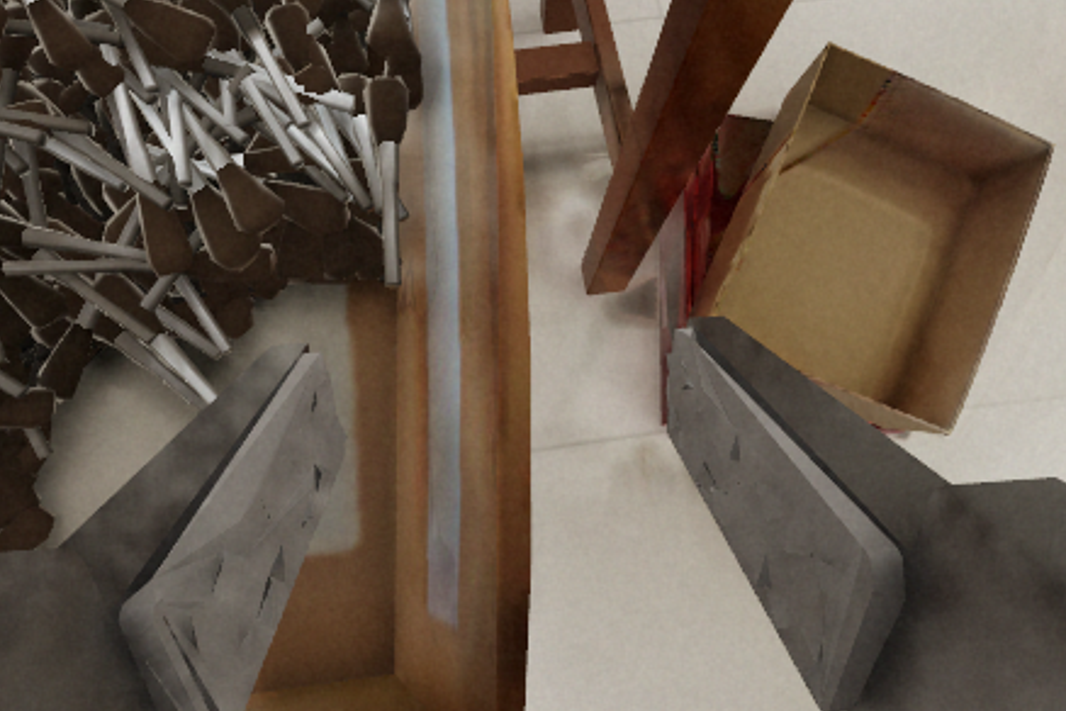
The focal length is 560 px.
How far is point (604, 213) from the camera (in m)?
0.58
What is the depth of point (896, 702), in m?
0.04
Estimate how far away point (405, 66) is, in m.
0.11
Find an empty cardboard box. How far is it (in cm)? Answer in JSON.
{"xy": [833, 249], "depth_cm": 60.4}
